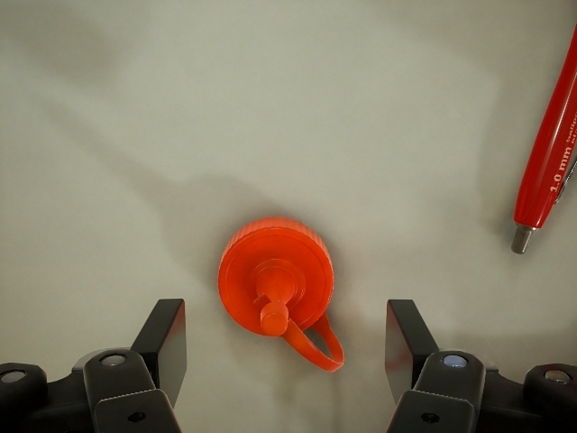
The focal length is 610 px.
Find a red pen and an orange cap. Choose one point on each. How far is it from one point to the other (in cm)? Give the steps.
Red pen: pixel (527, 215), depth ~ 21.5 cm
Orange cap: pixel (297, 284), depth ~ 21.3 cm
Difference across the image ~ 8.5 cm
Depth difference = 21.5 - 21.3 = 0.2 cm
Total distance = sqrt(difference across the image**2 + depth difference**2) = sqrt(8.5**2 + 0.2**2) = 8.5 cm
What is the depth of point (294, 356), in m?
0.239
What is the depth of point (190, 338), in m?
0.236
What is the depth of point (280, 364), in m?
0.239
